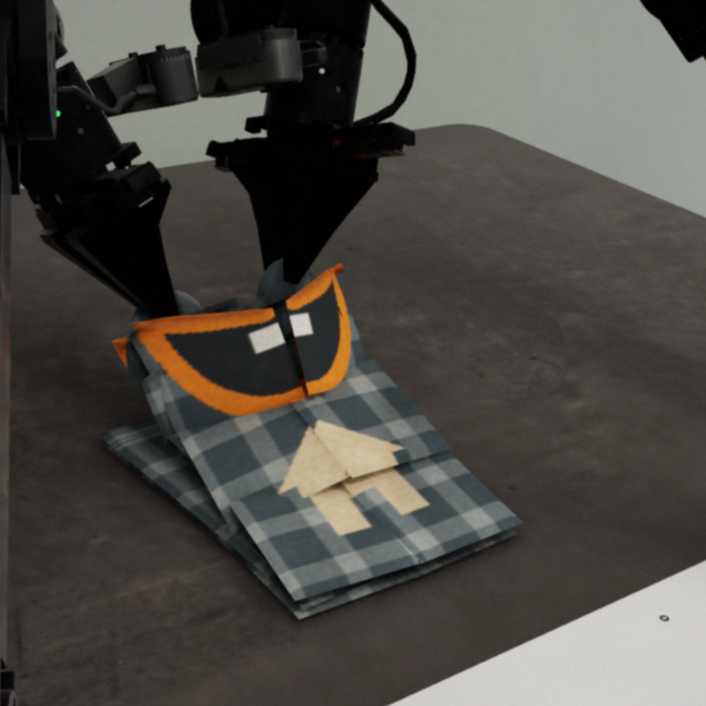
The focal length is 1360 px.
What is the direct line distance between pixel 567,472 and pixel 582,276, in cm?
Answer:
~32.8 centimetres
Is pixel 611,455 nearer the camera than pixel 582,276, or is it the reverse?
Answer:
It looks like pixel 611,455 is nearer.
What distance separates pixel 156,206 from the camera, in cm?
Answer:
Its depth is about 76.0 centimetres.
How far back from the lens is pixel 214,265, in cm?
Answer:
The camera is 111.1 centimetres from pixel 214,265.
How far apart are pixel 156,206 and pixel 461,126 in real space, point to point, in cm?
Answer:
Estimated: 80.4 centimetres.
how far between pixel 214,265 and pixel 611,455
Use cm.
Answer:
They're about 39.5 centimetres apart.
